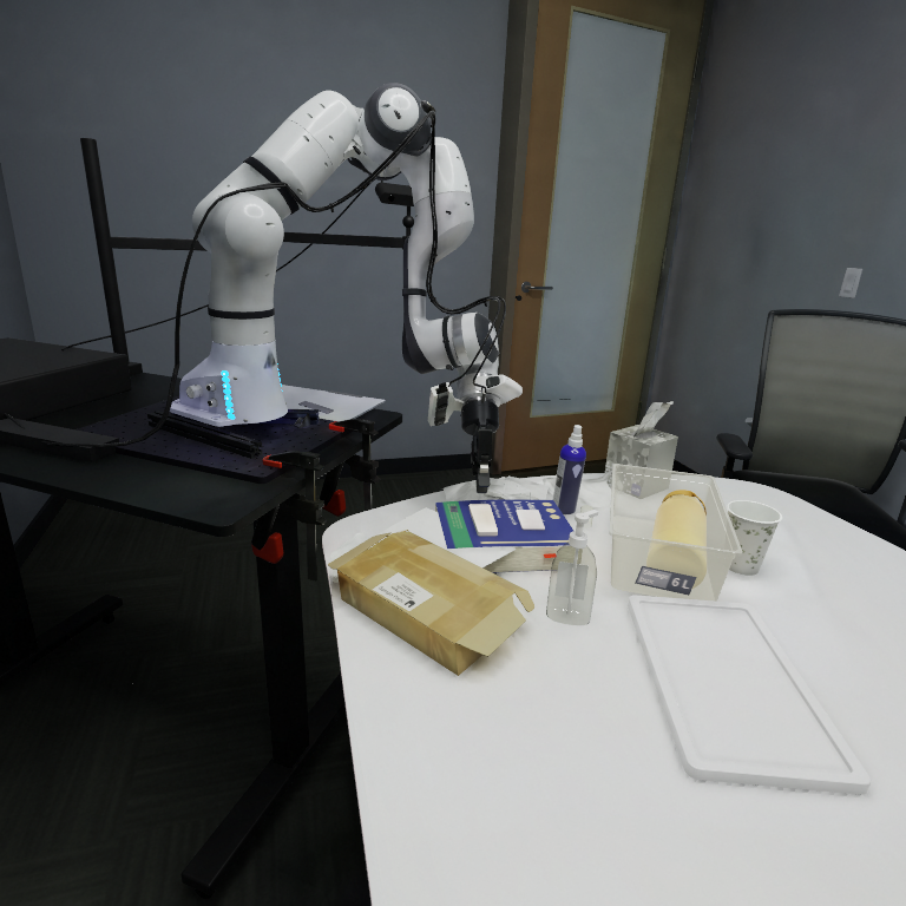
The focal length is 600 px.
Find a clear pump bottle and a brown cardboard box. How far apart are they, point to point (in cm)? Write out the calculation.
Clear pump bottle: at (572, 605), depth ≈ 87.2 cm
Brown cardboard box: at (452, 589), depth ≈ 86.0 cm
Difference in the image plane ≈ 17.8 cm
Depth difference = 87.2 − 86.0 = 1.2 cm
Straight-line distance = √(difference in the image plane² + depth difference²) = √(17.8² + 1.2²) = 17.8 cm
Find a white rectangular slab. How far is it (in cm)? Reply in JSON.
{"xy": [730, 693], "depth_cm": 75.3}
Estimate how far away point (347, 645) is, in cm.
82.4
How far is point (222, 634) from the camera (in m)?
1.948
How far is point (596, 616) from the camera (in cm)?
91.2
